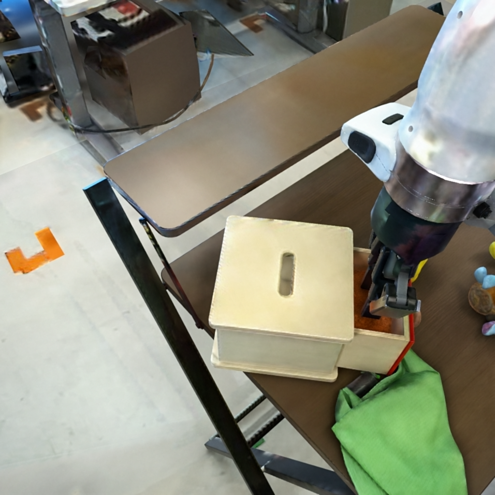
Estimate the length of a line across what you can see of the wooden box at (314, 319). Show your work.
Actual size ≈ 18.1 cm
Edge pixels: (307, 379), (326, 225)
Size in the image = √((326 - 307)² + (379 - 225)²) = 155 px
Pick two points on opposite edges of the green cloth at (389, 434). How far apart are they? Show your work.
Actual size ≈ 12.6 cm
Edge pixels: (341, 448), (448, 419)
Size in the image = √((448 - 341)² + (448 - 419)²) = 111 px
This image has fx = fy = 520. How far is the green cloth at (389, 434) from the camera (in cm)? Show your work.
Distance from the camera = focal length × actual size / size in the image = 520 × 12.6 / 111 = 59.0 cm
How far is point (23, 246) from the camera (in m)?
1.62
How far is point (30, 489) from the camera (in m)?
1.18
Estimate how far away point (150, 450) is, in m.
1.24
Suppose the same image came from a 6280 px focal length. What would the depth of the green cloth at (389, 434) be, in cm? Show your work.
Distance from the camera = focal length × actual size / size in the image = 6280 × 12.6 / 111 = 712.9 cm
